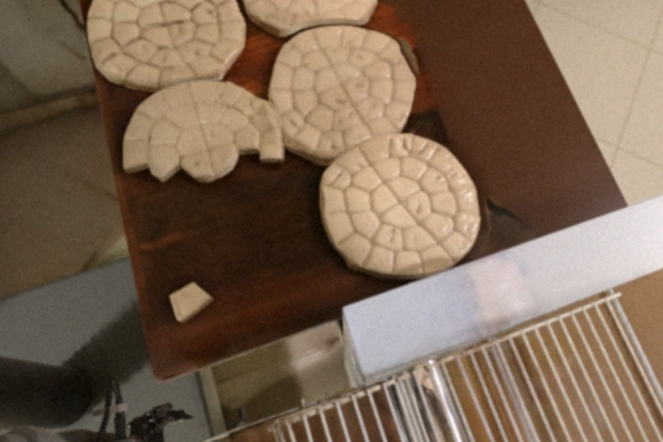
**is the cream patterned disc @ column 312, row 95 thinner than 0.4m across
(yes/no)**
yes

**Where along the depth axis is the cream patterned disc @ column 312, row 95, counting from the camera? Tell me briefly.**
1.125m or so.

